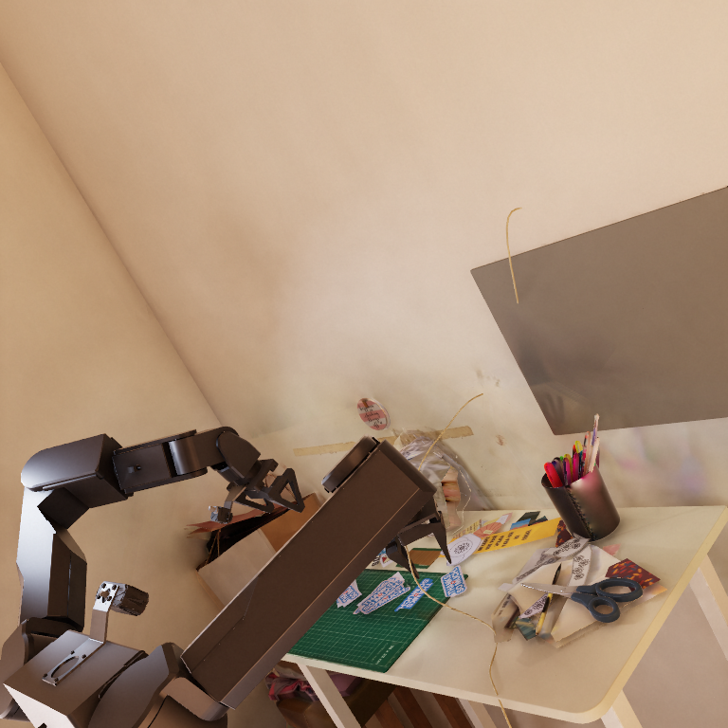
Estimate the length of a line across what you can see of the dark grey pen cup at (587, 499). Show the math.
Real size ≈ 8.1 cm
Opposite edges: (558, 513), (608, 490)
Size in the image = √((608 - 558)² + (513 - 490)²) = 55 px
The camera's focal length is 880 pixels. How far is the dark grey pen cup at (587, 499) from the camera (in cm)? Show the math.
Distance from the camera = focal length × real size / size in the image = 880 × 8.1 / 55 = 129.6 cm
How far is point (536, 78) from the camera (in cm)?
109.2
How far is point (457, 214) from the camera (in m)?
1.290
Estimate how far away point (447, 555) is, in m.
1.371
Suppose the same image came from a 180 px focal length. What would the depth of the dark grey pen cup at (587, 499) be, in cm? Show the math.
Distance from the camera = focal length × real size / size in the image = 180 × 8.1 / 55 = 26.5 cm
